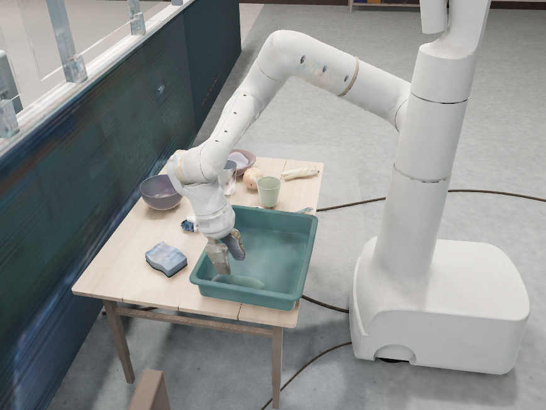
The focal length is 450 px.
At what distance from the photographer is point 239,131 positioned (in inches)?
43.35

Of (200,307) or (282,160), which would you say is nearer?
(200,307)

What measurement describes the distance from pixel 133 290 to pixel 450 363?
986 mm

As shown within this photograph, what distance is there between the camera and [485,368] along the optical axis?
1.42 meters

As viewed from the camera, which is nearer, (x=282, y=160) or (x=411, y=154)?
(x=411, y=154)

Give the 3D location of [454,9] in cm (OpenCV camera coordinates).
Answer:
(40.1, -43.2, 100.1)

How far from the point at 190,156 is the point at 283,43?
0.38 meters

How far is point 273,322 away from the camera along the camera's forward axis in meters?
1.09

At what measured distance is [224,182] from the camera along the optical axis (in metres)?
1.50

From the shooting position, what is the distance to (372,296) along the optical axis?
4.631 feet

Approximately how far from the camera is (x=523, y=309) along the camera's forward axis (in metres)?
1.34

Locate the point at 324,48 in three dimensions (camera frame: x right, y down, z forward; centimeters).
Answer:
(13.3, -39.9, 115.6)

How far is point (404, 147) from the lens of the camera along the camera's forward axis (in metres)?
1.19

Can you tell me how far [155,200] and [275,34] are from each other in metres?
0.61

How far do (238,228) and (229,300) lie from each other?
29.8 cm

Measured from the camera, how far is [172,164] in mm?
1020

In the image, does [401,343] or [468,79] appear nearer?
[468,79]

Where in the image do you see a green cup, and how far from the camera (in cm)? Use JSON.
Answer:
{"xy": [266, 189], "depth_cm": 142.6}
